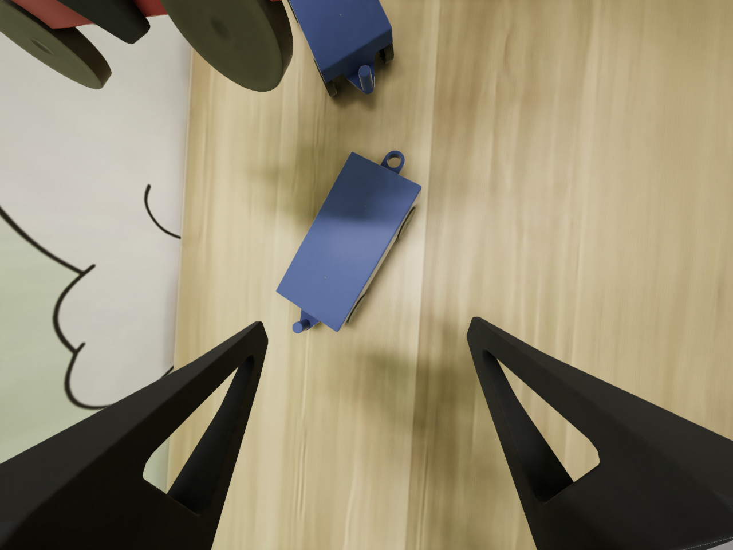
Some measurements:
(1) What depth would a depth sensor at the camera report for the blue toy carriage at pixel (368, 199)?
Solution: 8.0 inches
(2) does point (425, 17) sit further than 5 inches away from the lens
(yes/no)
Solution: Yes
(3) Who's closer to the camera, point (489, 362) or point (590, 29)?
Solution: Point (489, 362)
